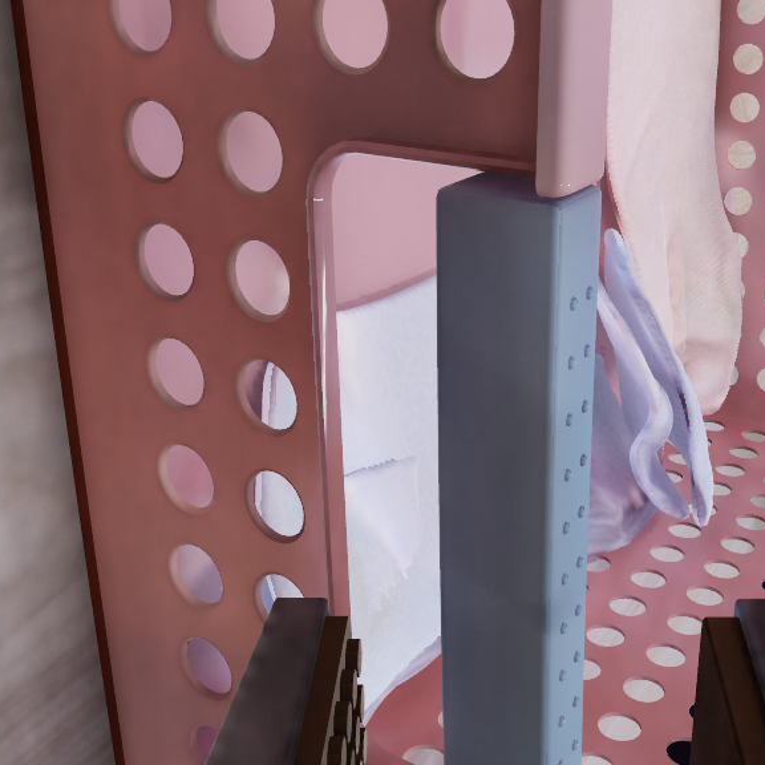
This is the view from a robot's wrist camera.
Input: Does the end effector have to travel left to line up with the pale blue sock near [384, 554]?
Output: Yes.
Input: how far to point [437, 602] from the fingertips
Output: Measured from the fingertips, point [437, 602] is 14.3 centimeters away.
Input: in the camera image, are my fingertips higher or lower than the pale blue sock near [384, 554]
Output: The fingertips are lower in the camera image.
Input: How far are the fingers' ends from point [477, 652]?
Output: Measured from the fingertips, point [477, 652] is 2.3 centimeters away.
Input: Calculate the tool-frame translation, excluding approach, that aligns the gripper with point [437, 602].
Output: The sideways and vertical offset from the gripper's axis to point [437, 602] is 1.5 centimeters left and 7.5 centimeters down.
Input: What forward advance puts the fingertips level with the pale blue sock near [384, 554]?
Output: Looking down the gripper's axis, the fingertips are behind the pale blue sock near [384, 554] by 11.5 centimeters.
